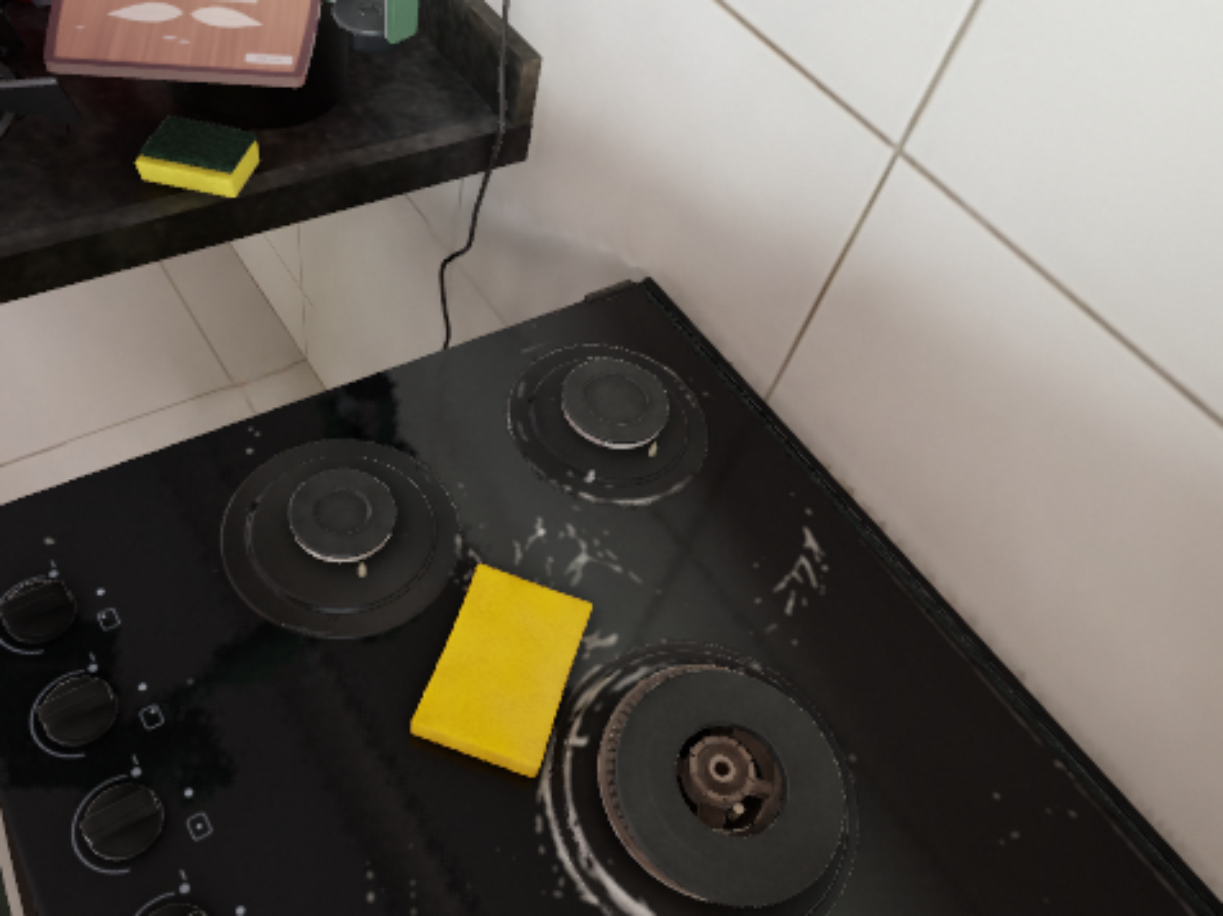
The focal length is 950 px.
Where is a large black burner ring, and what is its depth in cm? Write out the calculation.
Pixel: (670, 824)
Edges: (620, 733), (838, 842)
Apparent size = sqrt((838 - 620)^2 + (842 - 733)^2) = 244 px
Physical size ≈ 13.9 cm
Depth = focal length * physical size / apparent size = 950 * 13.9 / 244 = 54.1 cm
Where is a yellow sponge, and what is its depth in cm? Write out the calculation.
Pixel: (493, 676)
Edges: (471, 755), (534, 582)
Apparent size = sqrt((534 - 471)^2 + (755 - 582)^2) = 184 px
Physical size ≈ 11.9 cm
Depth = focal length * physical size / apparent size = 950 * 11.9 / 184 = 61.4 cm
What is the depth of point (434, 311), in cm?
128.8
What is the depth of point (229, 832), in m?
0.530
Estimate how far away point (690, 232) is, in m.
0.792
